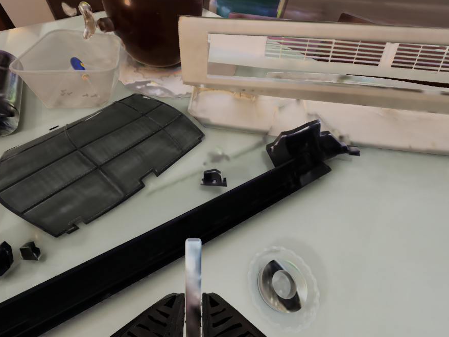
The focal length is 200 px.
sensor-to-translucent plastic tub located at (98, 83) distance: 402mm
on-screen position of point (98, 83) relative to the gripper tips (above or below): Above
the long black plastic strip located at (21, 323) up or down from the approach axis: Down
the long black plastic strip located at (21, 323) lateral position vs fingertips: Left by 183mm
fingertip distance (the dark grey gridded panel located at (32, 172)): 328mm
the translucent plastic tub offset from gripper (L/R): Left by 215mm
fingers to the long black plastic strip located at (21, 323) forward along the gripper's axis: 119mm
